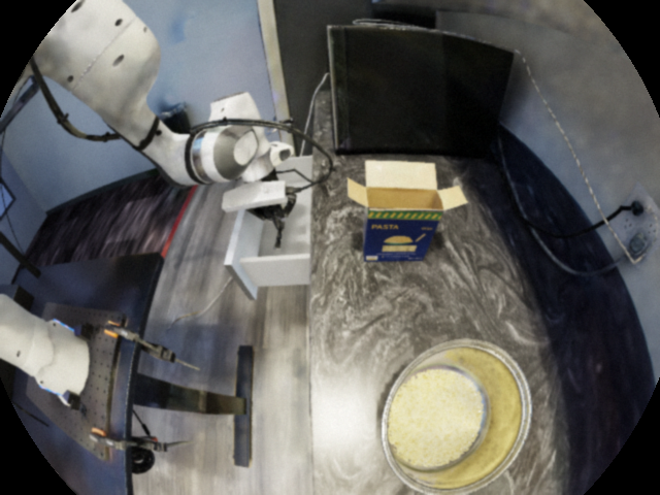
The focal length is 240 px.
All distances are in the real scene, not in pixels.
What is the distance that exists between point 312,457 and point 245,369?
94.4cm

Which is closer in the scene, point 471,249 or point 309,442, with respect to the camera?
point 471,249

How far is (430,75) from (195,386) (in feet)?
5.253

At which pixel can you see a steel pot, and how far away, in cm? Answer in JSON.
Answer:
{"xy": [467, 354], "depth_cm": 24.3}

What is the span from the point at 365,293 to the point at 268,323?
1.013 meters

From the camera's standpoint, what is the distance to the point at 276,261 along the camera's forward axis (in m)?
0.528

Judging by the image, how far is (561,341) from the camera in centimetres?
27.6

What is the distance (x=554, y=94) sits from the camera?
32.7 cm

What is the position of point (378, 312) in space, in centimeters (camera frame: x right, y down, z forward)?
(7.5, 10.0, 35.8)

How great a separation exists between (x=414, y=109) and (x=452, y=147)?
0.548ft

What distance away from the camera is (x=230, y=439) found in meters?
0.860

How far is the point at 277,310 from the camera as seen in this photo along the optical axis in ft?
4.253

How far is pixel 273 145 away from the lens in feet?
1.584

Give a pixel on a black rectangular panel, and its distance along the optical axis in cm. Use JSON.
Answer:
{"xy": [457, 88], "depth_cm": 44.7}

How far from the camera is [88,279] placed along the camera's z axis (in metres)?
0.415

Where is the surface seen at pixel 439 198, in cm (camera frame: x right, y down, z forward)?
(16.0, -7.1, 32.7)

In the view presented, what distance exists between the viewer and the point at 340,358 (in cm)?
32.0

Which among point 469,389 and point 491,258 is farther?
point 491,258

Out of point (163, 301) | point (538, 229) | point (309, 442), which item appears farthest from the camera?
point (163, 301)

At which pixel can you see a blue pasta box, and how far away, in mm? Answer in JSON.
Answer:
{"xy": [401, 212], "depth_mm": 317}
